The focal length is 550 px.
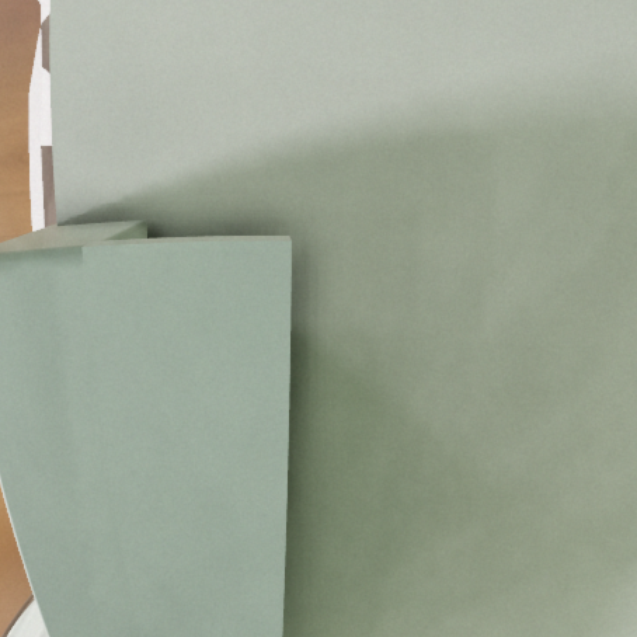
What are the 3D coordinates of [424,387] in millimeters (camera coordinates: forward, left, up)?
(63, -12, -8)

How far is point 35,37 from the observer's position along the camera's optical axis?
0.576 meters

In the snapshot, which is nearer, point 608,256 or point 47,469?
point 47,469

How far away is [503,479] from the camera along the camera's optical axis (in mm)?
68

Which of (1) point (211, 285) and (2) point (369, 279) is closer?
(1) point (211, 285)

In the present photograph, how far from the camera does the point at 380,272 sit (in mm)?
59

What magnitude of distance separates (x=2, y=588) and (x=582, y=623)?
40.95 inches

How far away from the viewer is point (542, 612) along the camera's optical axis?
7.7 cm

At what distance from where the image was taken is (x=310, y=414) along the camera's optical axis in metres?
0.063

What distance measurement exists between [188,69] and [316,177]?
0.017 meters

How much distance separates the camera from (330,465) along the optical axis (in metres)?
0.065

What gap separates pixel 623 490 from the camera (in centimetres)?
7.2

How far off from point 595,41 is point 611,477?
2.29 inches

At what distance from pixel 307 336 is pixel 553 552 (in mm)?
51

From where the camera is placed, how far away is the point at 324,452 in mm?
65

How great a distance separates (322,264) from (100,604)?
0.042m

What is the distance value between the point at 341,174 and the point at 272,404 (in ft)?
0.087

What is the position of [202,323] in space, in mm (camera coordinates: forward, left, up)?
(39, 8, 0)

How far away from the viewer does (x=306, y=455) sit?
0.064 meters

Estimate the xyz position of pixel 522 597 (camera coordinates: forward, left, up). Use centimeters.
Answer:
(7.5, -3.4, -4.3)
